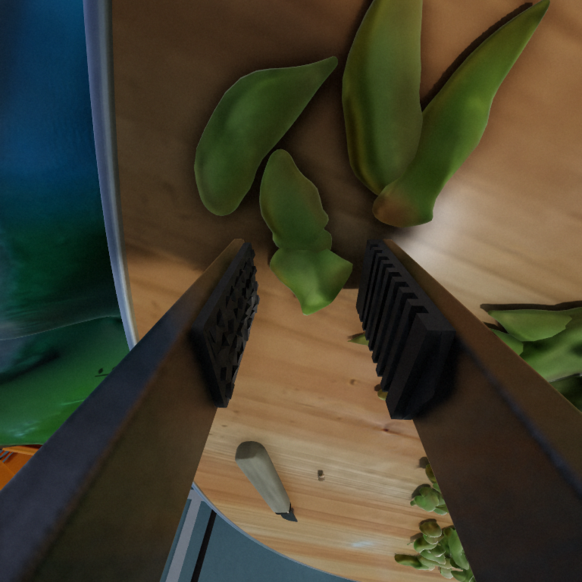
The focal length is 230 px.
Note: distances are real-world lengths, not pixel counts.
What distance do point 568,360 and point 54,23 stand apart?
24.8cm

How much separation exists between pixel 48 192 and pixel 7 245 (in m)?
0.032

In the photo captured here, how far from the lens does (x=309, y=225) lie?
65 millimetres

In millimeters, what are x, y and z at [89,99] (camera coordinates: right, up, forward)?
(-104, 99, 117)

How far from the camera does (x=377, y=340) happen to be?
0.179 feet

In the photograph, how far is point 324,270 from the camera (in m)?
0.070

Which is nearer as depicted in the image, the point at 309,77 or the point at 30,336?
the point at 309,77

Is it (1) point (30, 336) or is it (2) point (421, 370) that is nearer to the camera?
(2) point (421, 370)

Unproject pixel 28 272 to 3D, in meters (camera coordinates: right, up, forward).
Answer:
(-0.142, 0.010, 0.123)

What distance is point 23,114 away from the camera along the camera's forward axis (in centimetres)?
9.8

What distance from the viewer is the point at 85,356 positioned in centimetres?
29.2

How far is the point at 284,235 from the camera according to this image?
2.64 inches

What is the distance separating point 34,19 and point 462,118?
6.68 inches

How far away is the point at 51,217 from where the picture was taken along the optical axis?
118 millimetres

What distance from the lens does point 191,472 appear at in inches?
1.43

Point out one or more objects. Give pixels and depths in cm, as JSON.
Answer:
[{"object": "green pod", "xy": [218, 175], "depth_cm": 5.8}, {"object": "pod shell", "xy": [296, 273], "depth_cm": 7.5}, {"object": "small knife", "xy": [266, 486], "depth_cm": 16.0}]

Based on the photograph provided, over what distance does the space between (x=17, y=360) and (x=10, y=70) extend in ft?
0.916

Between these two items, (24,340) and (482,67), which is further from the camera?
(24,340)
